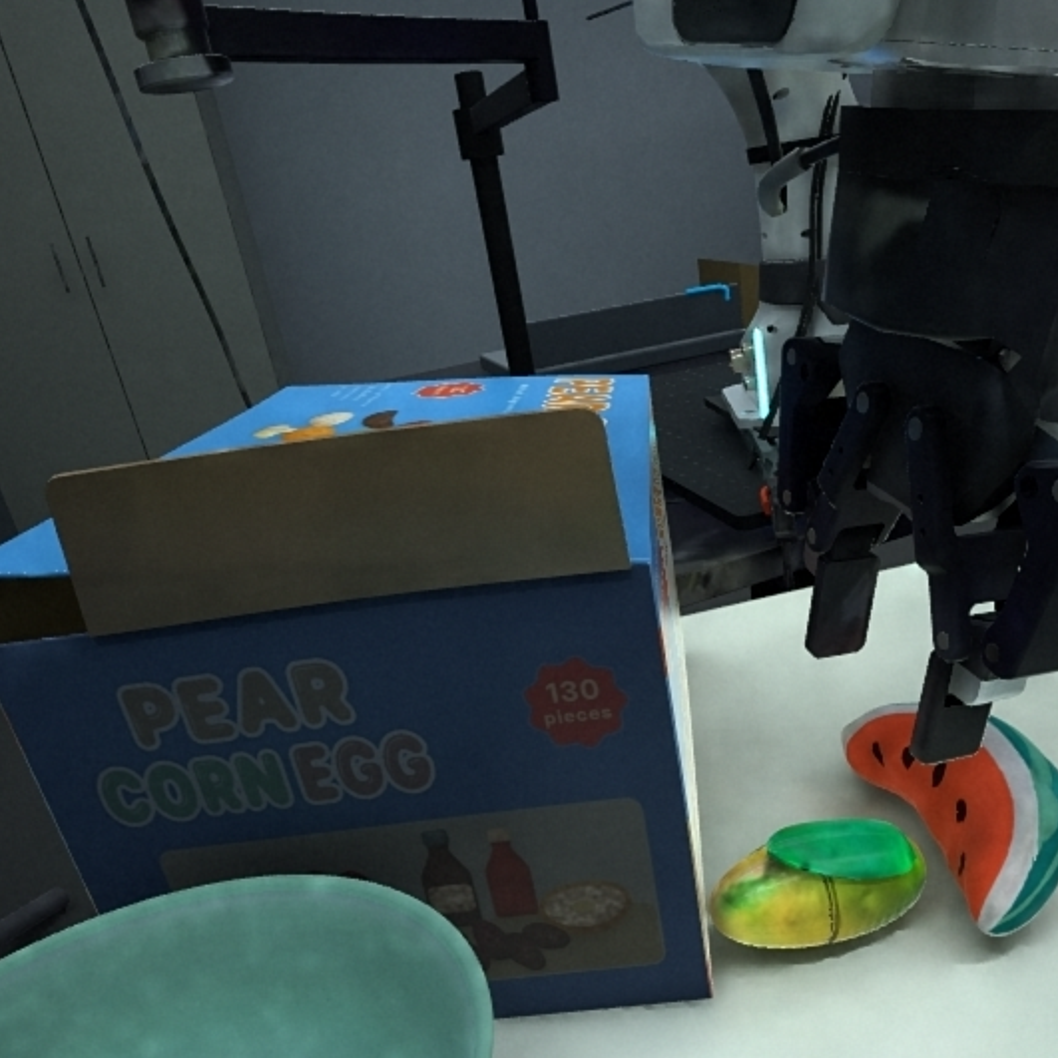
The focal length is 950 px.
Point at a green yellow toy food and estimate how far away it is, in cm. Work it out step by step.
Position in the image: (799, 873)
Edge pixels: (709, 900), (926, 864)
Apparent span = sqrt((926 - 709)**2 + (900 - 864)**2) = 220 px
True span ~ 7.9 cm
Distance from the camera = focal length * true span / apparent span = 950 * 7.9 / 220 = 34.1 cm
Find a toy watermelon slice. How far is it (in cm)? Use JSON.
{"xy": [1015, 849], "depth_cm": 31.6}
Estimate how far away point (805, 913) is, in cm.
32.0
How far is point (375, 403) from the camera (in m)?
0.46
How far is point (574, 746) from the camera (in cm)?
28.2
